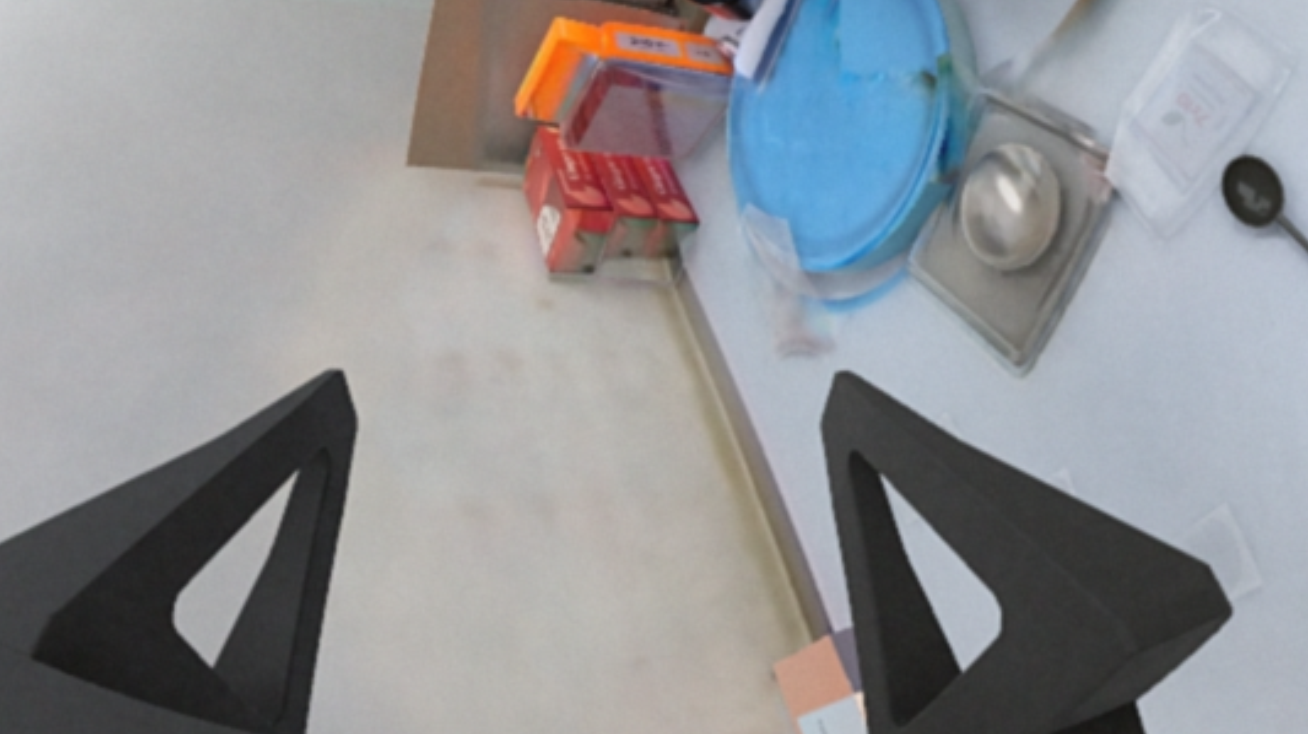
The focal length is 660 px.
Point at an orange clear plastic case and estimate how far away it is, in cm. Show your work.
Pixel: (590, 69)
Edges: (525, 80), (728, 98)
Size in pixels = √((728 − 525)² + (98 − 80)²) = 204 px
True size ≈ 24.1 cm
Depth = focal length × true size / size in pixels = 660 × 24.1 / 204 = 78.0 cm
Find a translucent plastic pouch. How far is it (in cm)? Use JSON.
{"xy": [1169, 109], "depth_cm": 28.3}
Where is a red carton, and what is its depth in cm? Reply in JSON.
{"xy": [624, 192], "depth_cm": 83.5}
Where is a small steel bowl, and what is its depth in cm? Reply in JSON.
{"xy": [1000, 217], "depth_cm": 41.9}
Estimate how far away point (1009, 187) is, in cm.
41.0
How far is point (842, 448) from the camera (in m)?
0.11
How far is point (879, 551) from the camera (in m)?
0.10
